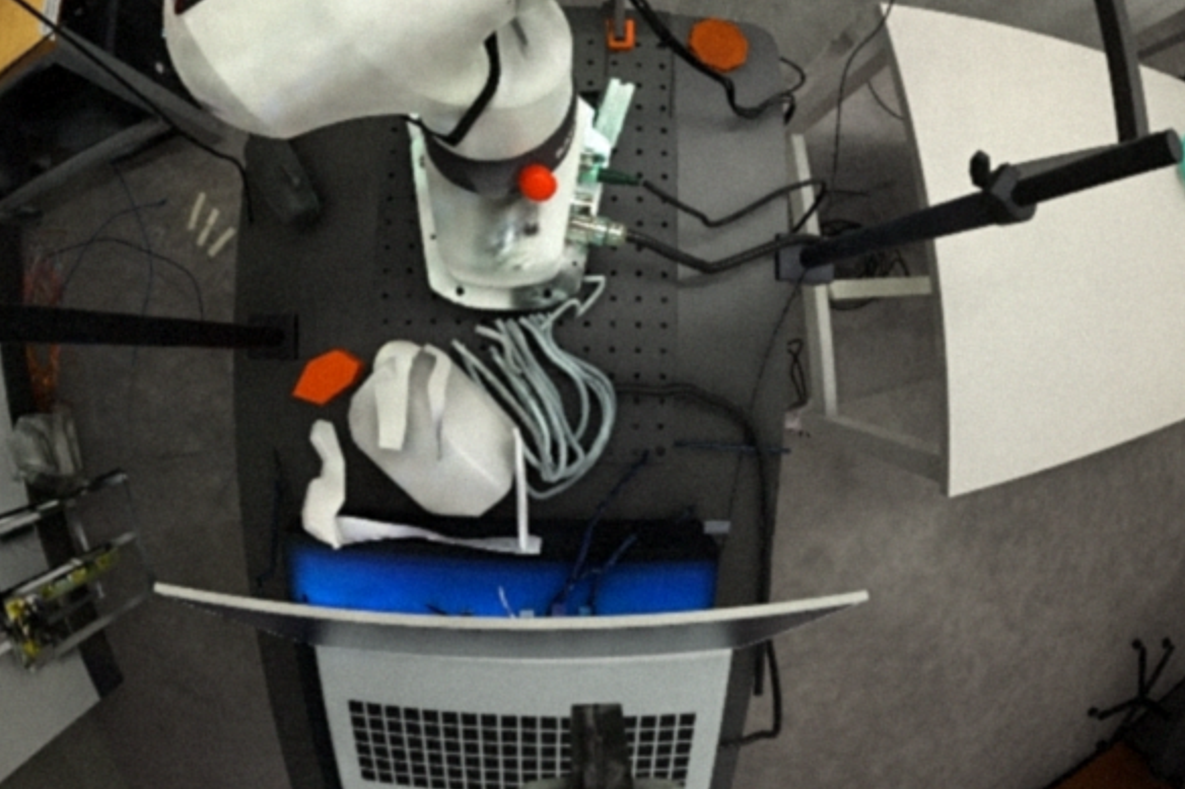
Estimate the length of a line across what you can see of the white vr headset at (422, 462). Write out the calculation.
Real span: about 17.3 cm
Edge pixels: (421, 537), (425, 347)
Span in the image = sqrt((425 - 421)^2 + (537 - 347)^2) = 190 px
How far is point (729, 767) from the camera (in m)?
0.617
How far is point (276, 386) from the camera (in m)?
0.589
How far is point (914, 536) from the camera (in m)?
1.483
